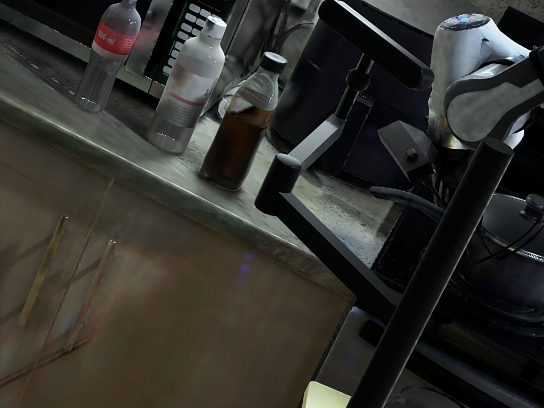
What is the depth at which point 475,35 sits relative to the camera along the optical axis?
2474mm

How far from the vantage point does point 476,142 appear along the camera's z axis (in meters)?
2.413

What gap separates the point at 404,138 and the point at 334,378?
36.5 centimetres

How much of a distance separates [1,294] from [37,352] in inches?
4.28

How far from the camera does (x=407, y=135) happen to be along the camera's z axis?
257.8cm

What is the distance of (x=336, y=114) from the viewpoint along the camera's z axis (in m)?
2.280

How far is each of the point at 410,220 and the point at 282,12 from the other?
58.0 cm

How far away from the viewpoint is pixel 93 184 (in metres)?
2.794

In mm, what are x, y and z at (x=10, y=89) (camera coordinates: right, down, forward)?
(-396, -173, 2798)

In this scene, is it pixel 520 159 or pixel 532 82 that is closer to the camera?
pixel 532 82

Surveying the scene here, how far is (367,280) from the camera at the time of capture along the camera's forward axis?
195.3 cm

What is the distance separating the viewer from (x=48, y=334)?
9.535ft

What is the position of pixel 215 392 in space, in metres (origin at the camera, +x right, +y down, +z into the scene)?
(-0.087, 0.291, 2.853)

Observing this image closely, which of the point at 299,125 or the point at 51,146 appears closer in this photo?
the point at 51,146

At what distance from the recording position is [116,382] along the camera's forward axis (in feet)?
9.480

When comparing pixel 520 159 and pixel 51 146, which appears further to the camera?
pixel 520 159

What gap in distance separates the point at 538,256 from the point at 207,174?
51.9 cm
